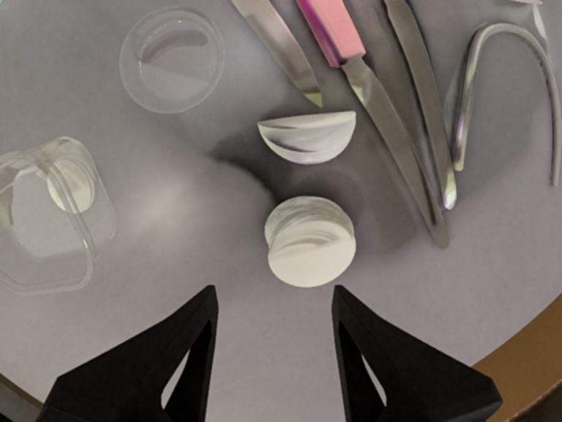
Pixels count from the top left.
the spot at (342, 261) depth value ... 17.1 cm.
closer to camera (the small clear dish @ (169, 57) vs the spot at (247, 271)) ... The small clear dish @ (169, 57).
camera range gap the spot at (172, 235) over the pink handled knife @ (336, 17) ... 7.0 cm.
